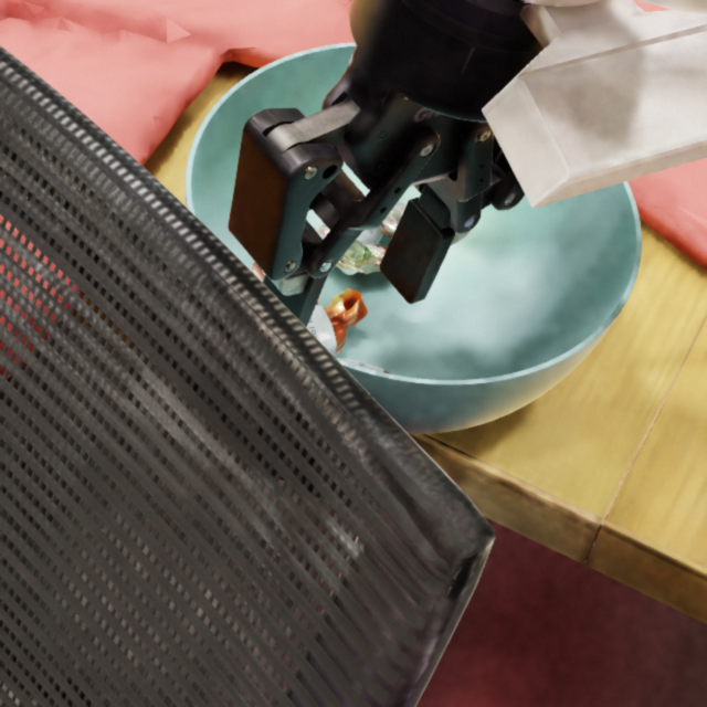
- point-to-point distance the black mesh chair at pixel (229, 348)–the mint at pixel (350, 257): 22.6 centimeters.
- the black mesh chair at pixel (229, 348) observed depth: 67.6 centimeters.
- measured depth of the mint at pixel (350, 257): 89.6 centimeters.
